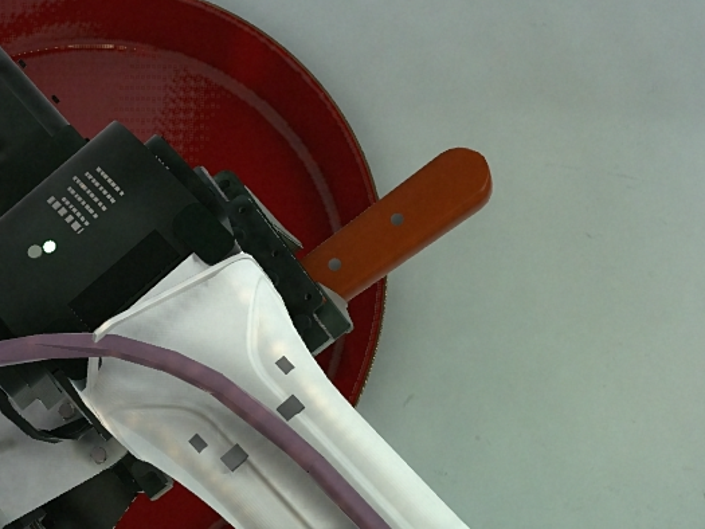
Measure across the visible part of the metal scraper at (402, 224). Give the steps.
True span ≈ 2.6 cm
Endpoints: (382, 197), (421, 249)
Span in pixels = √((421 - 382)² + (249 - 197)²) = 65 px
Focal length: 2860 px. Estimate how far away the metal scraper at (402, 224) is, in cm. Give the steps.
Distance from the camera = focal length · true span / span in pixels = 2860 · 2.6 / 65 = 114.4 cm
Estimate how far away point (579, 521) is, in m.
1.229
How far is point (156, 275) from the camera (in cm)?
83.4
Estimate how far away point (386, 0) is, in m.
1.329
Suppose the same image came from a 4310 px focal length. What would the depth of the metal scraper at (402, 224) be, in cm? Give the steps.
Distance from the camera = focal length · true span / span in pixels = 4310 · 2.6 / 65 = 172.4 cm
